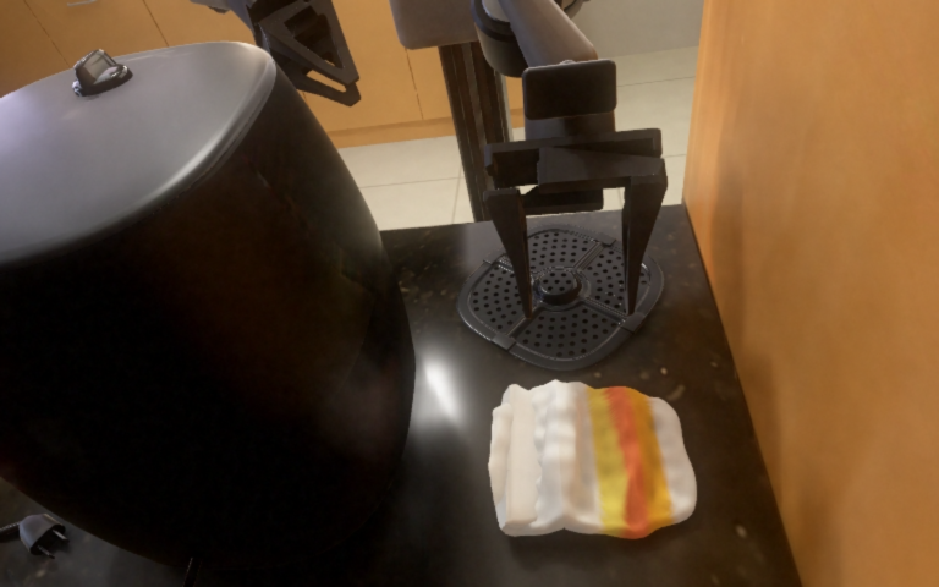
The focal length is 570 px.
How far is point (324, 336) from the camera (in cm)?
27.9
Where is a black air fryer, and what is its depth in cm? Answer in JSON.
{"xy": [187, 307], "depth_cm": 22.2}
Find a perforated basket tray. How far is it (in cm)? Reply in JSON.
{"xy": [564, 302], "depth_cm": 47.8}
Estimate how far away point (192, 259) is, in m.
0.219
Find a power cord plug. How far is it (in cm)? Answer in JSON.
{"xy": [49, 530], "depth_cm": 40.0}
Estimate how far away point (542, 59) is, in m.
0.340
